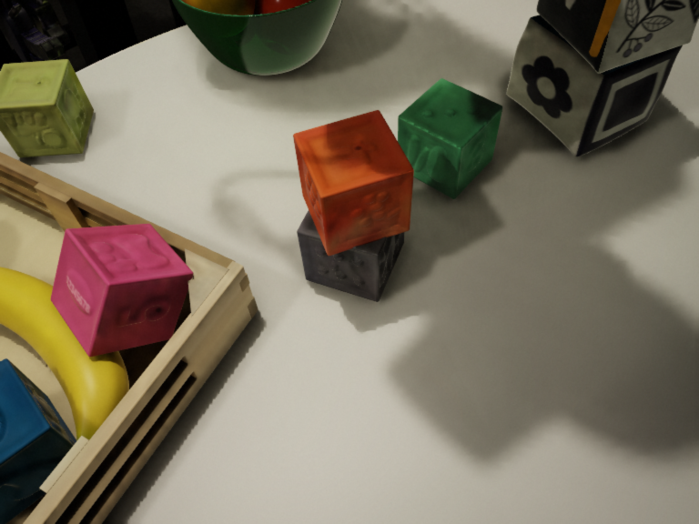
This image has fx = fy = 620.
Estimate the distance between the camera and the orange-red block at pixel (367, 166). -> Roughly 33.9 centimetres from the viewpoint.
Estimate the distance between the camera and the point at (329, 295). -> Roughly 41.7 centimetres from the viewpoint.
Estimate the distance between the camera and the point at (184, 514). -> Roughly 34.0 centimetres from the viewpoint.
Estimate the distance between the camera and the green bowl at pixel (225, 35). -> Roughly 48.4 centimetres from the viewpoint.
